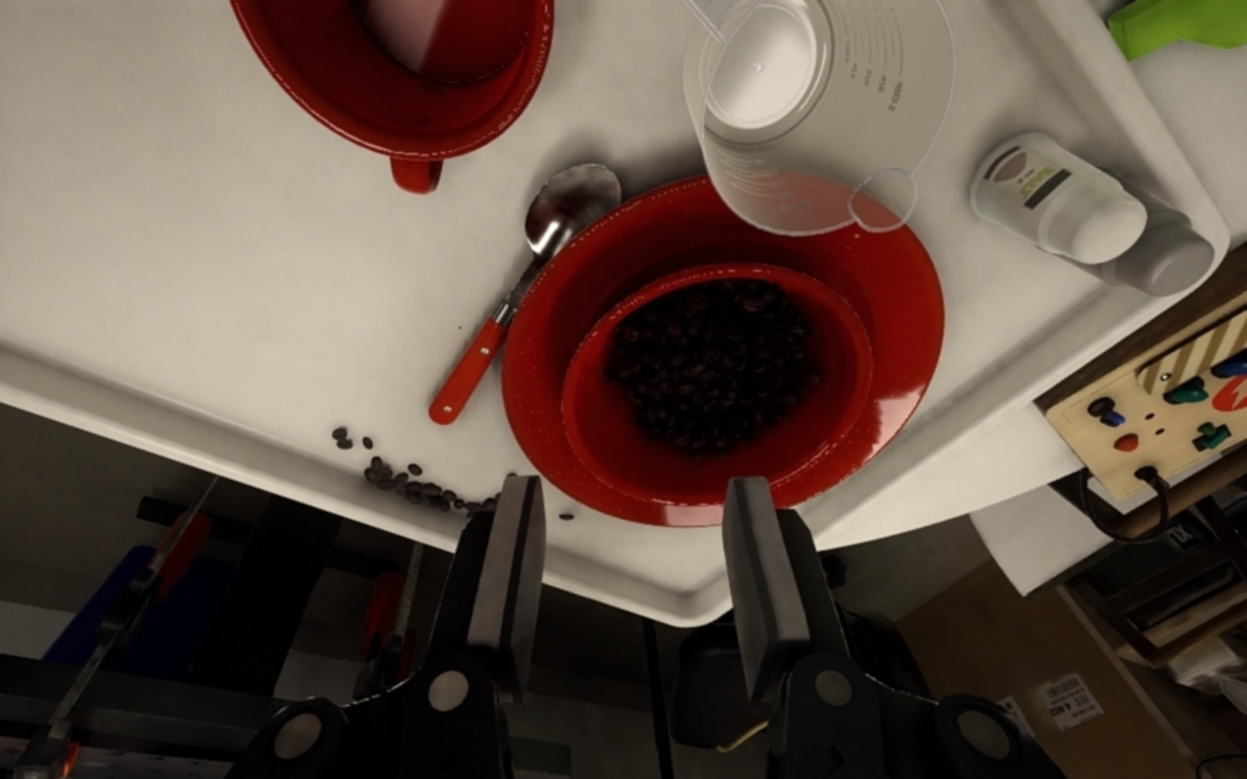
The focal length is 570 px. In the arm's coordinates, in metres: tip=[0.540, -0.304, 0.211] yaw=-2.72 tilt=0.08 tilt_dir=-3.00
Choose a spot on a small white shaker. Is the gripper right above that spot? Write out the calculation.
Small white shaker: at (1010, 195)
Spot straight below the gripper: (597, 189)
Offset right in the picture ≈ 0.195 m
Offset up in the picture ≈ -0.003 m
Picture right, in the arm's axes = (cos(yaw), sin(yaw)) = (cos(-2.72), sin(-2.72)) = (-0.912, -0.409)
Picture up, in the arm's axes = (-sin(yaw), cos(yaw)) = (0.409, -0.912)
Move = offset right × picture right + offset up × picture up = 0.195 × (-0.912, -0.409) + (-0.003) × (0.409, -0.912) = (-0.179, -0.077) m
Goal = tip + move = (0.540, -0.304) + (-0.179, -0.077) = (0.361, -0.381) m
Length of the move = √((-0.179)² + (-0.077)²) = 0.195 m
Lined up (within 0.02 m)? 0.195 ≥ 0.02, so no
